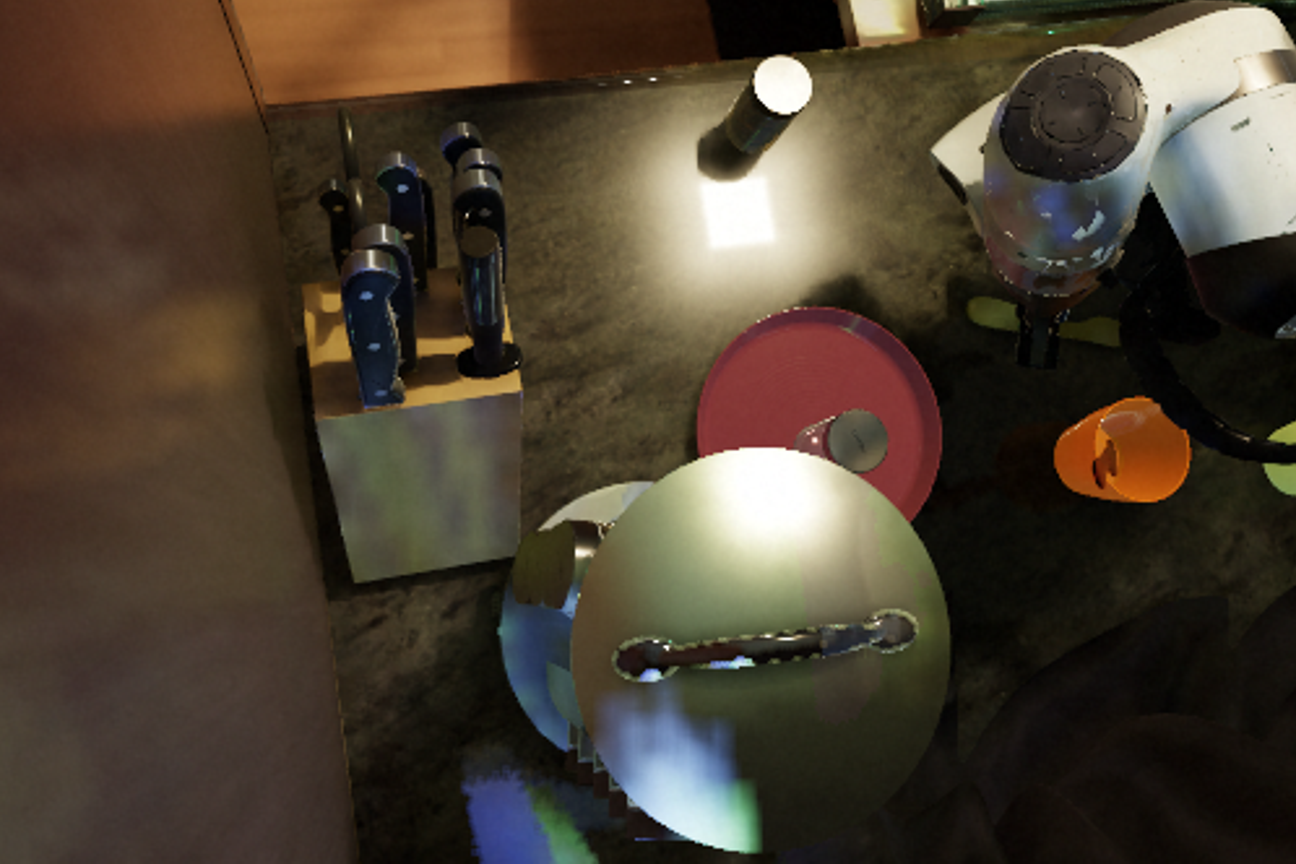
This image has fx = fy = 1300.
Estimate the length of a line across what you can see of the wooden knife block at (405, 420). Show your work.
Real size: about 11.0 cm
Opposite edges: (317, 435), (522, 401)
Size in the image = sqrt((522 - 317)^2 + (435 - 401)^2) = 208 px
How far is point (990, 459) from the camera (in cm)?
99.9
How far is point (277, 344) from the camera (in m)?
0.776
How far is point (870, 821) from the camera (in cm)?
72.5
